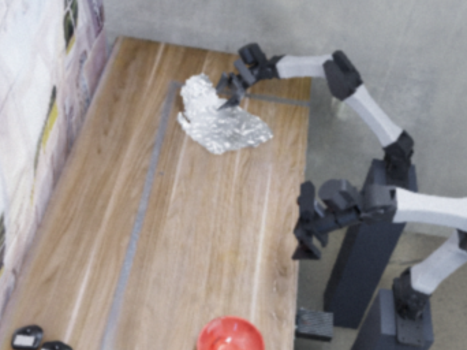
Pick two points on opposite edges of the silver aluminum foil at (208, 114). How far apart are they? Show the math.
Actual span ≈ 27.7 cm
Opposite edges: (181, 92), (247, 146)
Span in pixels = √((247 − 181)² + (146 − 92)²) = 85 px
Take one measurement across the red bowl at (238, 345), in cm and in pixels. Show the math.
Actual span ≈ 16.7 cm
Opposite edges: (196, 347), (264, 347)
Span in pixels = 264 − 196 = 68 px
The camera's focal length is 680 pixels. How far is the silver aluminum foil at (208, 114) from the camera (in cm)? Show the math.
Distance = focal length × actual span ÷ span in pixels = 680 × 27.7 ÷ 85 = 221.6 cm
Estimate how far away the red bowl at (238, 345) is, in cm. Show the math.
Distance = focal length × actual span ÷ span in pixels = 680 × 16.7 ÷ 68 = 167.0 cm
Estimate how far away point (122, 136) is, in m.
2.182
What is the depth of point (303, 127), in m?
2.304
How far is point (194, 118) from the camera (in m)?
2.258
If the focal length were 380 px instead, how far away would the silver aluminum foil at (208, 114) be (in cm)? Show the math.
Distance = focal length × actual span ÷ span in pixels = 380 × 27.7 ÷ 85 = 123.8 cm
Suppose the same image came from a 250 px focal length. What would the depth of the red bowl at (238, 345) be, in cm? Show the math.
Distance = focal length × actual span ÷ span in pixels = 250 × 16.7 ÷ 68 = 61.4 cm
